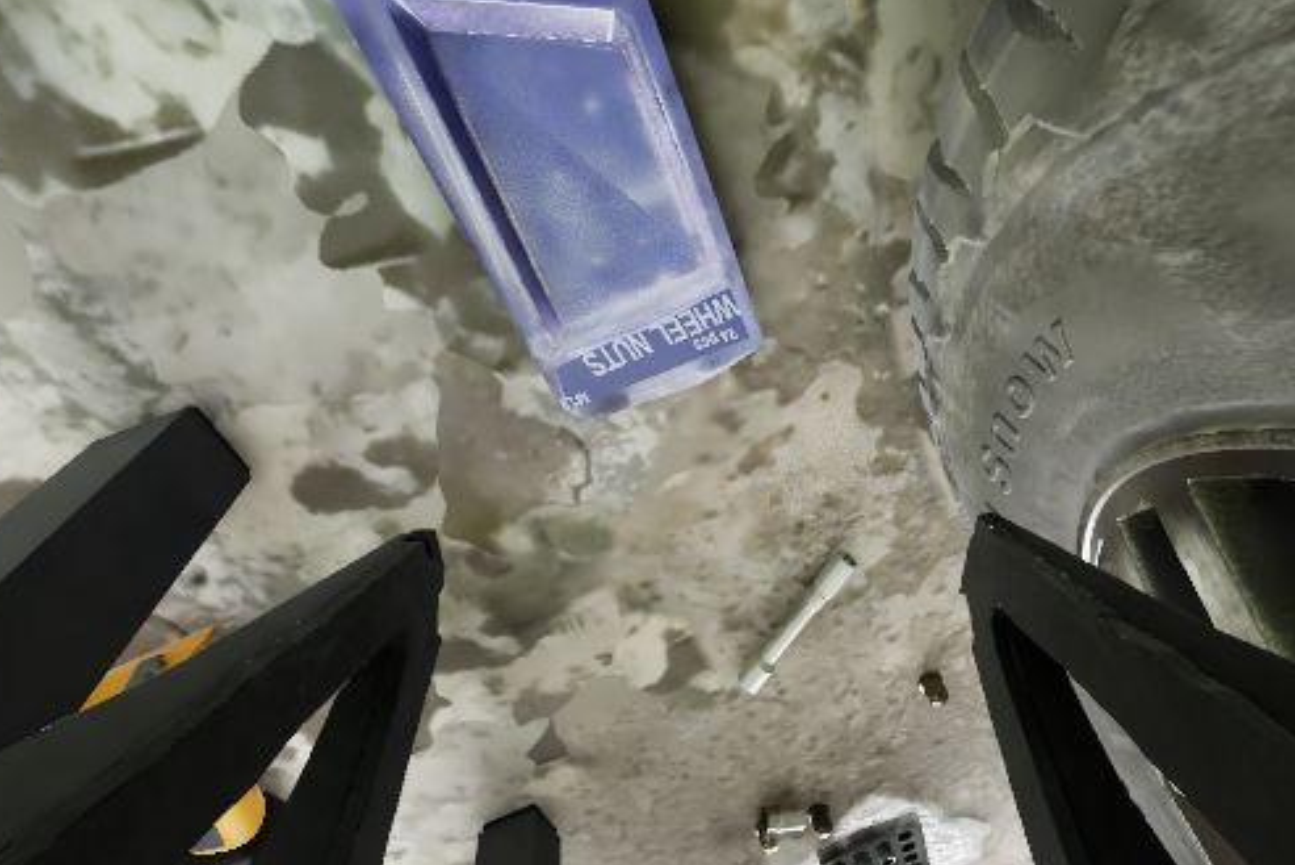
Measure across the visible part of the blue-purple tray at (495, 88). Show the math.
Real span ≈ 13.6 cm
Edges: (436, 185), (666, 56)
Span in pixels = √((666 - 436)² + (185 - 56)²) = 264 px
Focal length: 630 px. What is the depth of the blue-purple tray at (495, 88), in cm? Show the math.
Distance from the camera = focal length · real span / span in pixels = 630 · 13.6 / 264 = 32.5 cm
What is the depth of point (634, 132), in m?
0.350
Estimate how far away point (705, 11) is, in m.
0.341
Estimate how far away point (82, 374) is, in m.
0.351
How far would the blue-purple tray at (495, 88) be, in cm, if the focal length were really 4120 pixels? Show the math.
Distance from the camera = focal length · real span / span in pixels = 4120 · 13.6 / 264 = 212.2 cm
